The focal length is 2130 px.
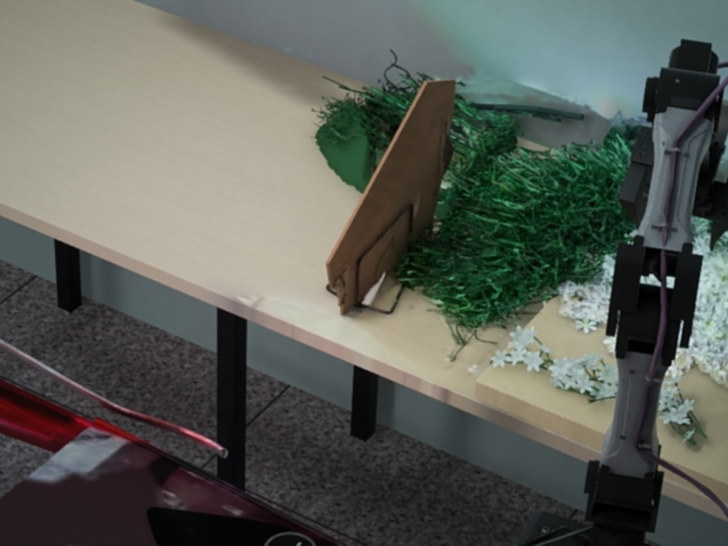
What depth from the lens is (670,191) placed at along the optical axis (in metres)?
2.274

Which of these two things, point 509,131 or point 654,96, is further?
point 509,131

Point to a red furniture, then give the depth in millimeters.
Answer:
(41, 418), 3237 millimeters

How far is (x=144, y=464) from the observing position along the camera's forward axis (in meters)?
3.091

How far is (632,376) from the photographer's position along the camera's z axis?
2343mm

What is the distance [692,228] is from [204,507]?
0.803m

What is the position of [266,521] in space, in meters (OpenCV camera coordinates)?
(-0.137, 0.351, 3.007)

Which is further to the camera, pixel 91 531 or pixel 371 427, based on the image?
pixel 371 427

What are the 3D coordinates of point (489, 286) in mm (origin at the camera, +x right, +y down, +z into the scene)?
(177, 19, 3011)

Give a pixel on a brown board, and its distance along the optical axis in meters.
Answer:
(402, 171), 2.981 meters

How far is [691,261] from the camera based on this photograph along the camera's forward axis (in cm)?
223.8

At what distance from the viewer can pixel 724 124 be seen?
252.0 centimetres

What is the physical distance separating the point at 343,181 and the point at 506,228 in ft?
1.129

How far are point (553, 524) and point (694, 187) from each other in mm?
500

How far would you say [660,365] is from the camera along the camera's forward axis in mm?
2323

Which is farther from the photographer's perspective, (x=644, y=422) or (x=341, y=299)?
(x=341, y=299)

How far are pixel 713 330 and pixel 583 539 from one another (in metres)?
0.482

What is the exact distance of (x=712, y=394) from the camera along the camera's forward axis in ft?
9.273

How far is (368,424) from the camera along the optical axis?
3.817 m
